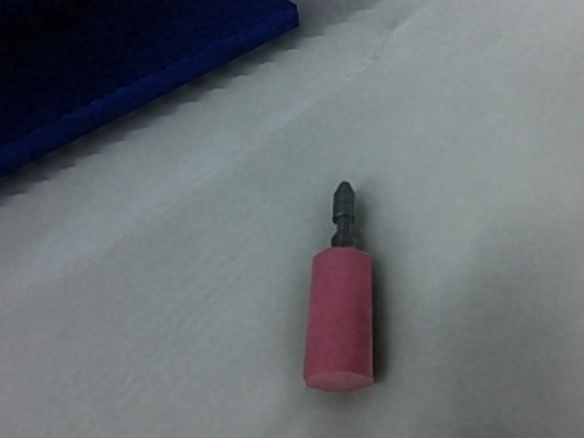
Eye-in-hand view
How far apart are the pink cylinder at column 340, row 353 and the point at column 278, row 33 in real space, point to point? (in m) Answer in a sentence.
The Euclidean distance from the pink cylinder at column 340, row 353 to the point at column 278, row 33 measures 0.155m.

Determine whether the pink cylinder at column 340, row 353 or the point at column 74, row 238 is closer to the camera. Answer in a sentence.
Checking the pink cylinder at column 340, row 353 against the point at column 74, row 238, the one with less depth is the pink cylinder at column 340, row 353.

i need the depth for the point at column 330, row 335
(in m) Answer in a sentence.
Measured from the camera, the point at column 330, row 335 is 0.105m away.

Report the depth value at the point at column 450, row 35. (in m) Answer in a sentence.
Judging by eye, the point at column 450, row 35 is 0.193m from the camera.

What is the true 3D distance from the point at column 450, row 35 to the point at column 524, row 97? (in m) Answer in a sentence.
In the real scene, the point at column 450, row 35 and the point at column 524, row 97 are separated by 0.052m, point to point.

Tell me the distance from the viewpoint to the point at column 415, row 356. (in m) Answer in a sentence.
The camera sees the point at column 415, row 356 at a depth of 0.115m.

